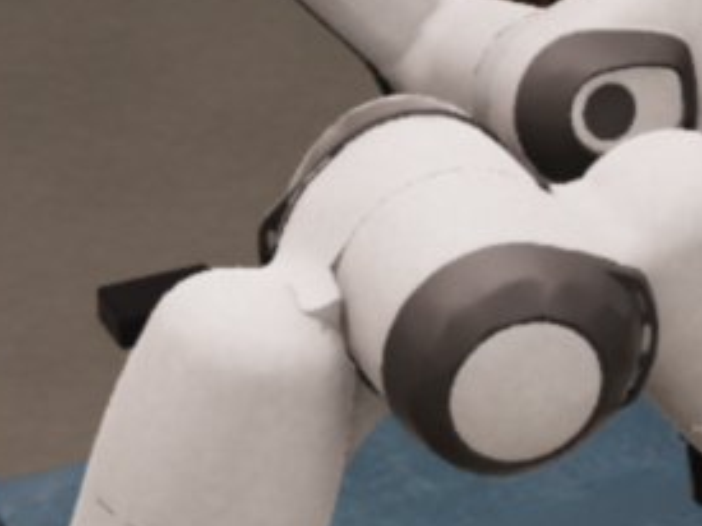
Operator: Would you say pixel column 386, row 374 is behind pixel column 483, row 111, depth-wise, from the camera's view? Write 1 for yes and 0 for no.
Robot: 0
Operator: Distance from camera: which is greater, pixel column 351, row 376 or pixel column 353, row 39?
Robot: Pixel column 353, row 39.
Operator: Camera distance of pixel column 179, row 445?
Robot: ~195cm.
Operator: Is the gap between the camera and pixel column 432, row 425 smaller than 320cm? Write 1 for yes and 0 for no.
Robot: 1
